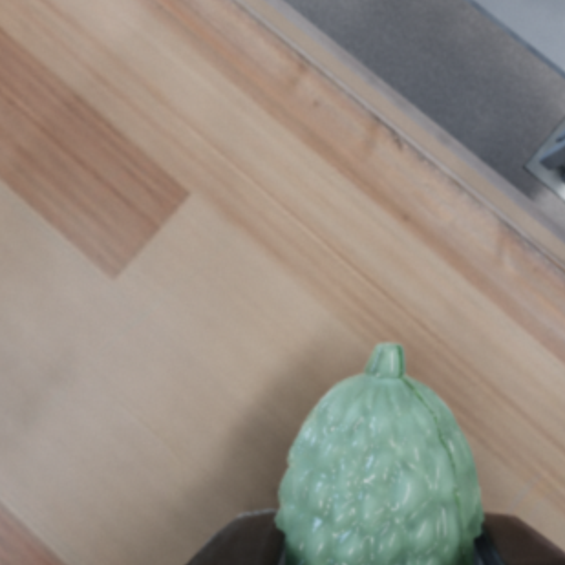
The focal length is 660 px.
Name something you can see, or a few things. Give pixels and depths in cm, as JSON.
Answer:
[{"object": "green bumpy vegetable", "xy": [375, 428], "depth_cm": 12.5}]

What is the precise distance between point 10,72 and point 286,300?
0.10m

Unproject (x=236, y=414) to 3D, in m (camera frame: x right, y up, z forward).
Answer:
(-0.010, -0.032, 0.181)

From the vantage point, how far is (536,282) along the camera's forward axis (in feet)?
0.55

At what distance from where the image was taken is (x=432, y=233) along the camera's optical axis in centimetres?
17.2

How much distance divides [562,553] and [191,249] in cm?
11.2

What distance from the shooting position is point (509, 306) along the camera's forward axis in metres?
0.17

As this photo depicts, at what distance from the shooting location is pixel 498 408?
171 mm

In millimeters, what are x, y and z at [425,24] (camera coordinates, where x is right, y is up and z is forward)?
(154, 279, 665)

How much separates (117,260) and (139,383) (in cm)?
3.2

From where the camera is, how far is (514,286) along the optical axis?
0.554ft

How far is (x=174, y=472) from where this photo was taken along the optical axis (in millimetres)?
184

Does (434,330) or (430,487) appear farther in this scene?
(434,330)

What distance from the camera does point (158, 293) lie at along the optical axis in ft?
0.60

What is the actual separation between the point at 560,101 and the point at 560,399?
573 mm

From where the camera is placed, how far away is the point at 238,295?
0.589ft
